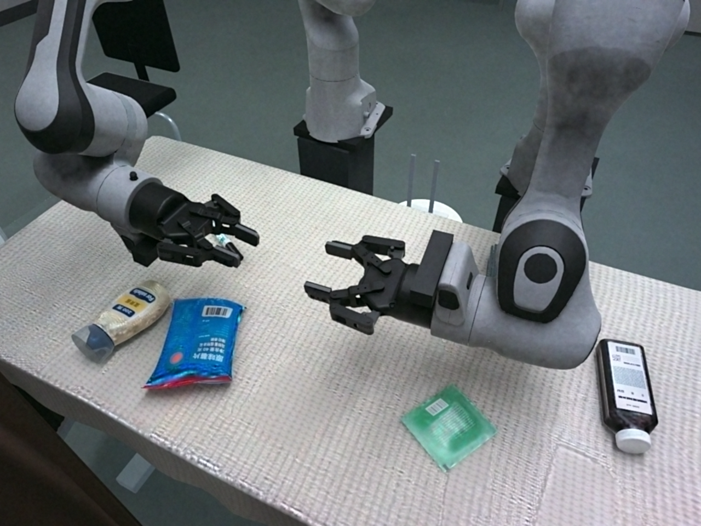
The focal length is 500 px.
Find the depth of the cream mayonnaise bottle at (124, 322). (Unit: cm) about 75.8 centimeters
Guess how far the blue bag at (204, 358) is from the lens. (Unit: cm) about 71.8 centimeters
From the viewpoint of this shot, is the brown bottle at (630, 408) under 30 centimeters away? no
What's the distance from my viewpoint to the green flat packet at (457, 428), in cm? about 67.1 centimeters
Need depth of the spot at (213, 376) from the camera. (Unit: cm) about 70.4 centimeters
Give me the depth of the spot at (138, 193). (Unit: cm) about 69.5 centimeters
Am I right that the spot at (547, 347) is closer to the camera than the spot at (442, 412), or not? yes
